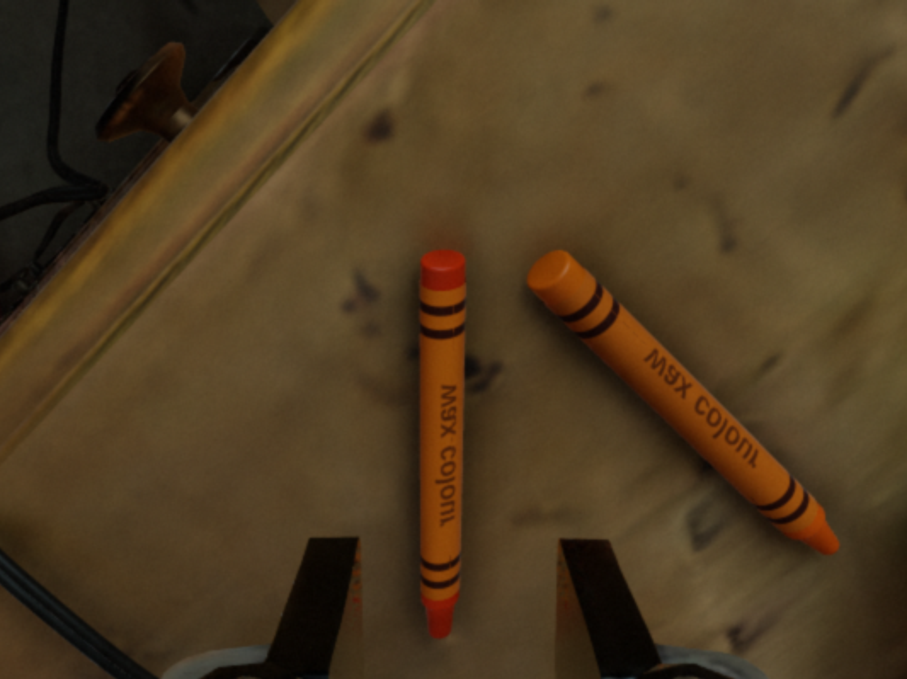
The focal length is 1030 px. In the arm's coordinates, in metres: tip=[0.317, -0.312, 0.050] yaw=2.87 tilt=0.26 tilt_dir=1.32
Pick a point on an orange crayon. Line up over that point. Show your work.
Orange crayon: at (441, 436)
Spot straight below the gripper: (452, 413)
Error right in the image ≈ -0.002 m
Error up in the image ≈ -0.005 m
Image right, in the arm's axes = (cos(yaw), sin(yaw)) = (cos(2.87), sin(2.87)) = (-0.963, 0.268)
Image up, in the arm's axes = (-sin(yaw), cos(yaw)) = (-0.268, -0.963)
Move = error right * image right + error up * image up = -0.002 * (-0.963, 0.268) + (-0.005) * (-0.268, -0.963) = (0.003, 0.004) m
Target = tip + move = (0.317, -0.312) + (0.003, 0.004) = (0.320, -0.308) m
Length of the move = sqrt(0.003^2 + 0.004^2) = 0.005 m
Lined up before the move (within 0.02 m)? 0.005 < 0.02, so yes
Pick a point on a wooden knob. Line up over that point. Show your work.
Wooden knob: at (133, 102)
Spot straight below the gripper: (452, 413)
Error right in the image ≈ -0.075 m
Error up in the image ≈ 0.036 m
Image right, in the arm's axes = (cos(yaw), sin(yaw)) = (cos(2.87), sin(2.87)) = (-0.963, 0.268)
Image up, in the arm's axes = (-sin(yaw), cos(yaw)) = (-0.268, -0.963)
Move = error right * image right + error up * image up = -0.075 * (-0.963, 0.268) + 0.036 * (-0.268, -0.963) = (0.063, -0.055) m
Target = tip + move = (0.317, -0.312) + (0.063, -0.055) = (0.380, -0.367) m
Length of the move = sqrt(0.063^2 + (-0.055)^2) = 0.084 m
Lined up before the move (within 0.02 m)? 0.084 >= 0.02, so no
